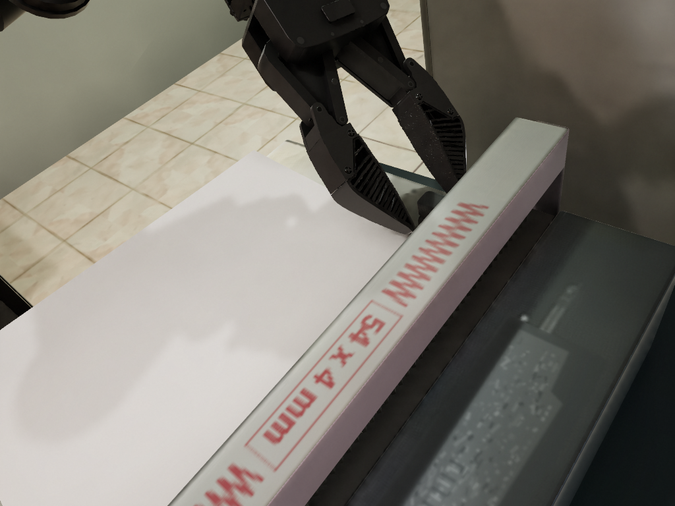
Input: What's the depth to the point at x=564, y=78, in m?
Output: 0.572
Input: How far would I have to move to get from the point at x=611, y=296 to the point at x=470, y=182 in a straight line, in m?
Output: 0.094
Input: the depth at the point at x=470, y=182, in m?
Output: 0.274
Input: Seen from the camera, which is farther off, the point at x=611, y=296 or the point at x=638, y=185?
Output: point at x=638, y=185
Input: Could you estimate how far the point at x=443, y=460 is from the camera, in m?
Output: 0.237
